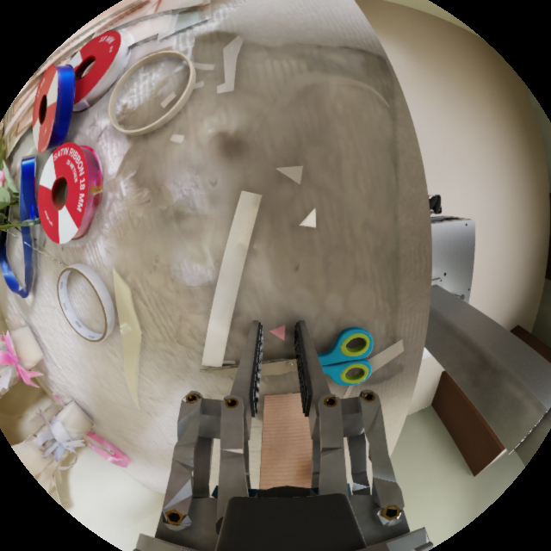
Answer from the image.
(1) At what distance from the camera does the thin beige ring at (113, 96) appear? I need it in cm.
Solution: Around 10.0 cm.
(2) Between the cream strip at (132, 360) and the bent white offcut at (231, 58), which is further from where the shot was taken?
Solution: The cream strip, it's more distant.
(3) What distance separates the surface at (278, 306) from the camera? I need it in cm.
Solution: That's 16.2 cm.
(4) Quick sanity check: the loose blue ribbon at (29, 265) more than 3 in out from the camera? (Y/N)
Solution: Y
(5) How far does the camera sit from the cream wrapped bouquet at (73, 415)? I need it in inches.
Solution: I'd estimate 8.5 in.
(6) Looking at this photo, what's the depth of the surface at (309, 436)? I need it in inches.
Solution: Maybe 5.5 in.
